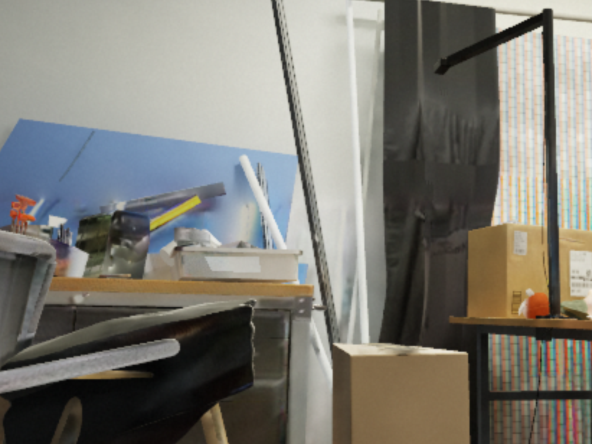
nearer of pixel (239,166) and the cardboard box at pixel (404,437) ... The cardboard box at pixel (404,437).
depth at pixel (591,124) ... 2.71 m.
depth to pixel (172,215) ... 2.53 m.
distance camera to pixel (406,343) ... 2.38 m.
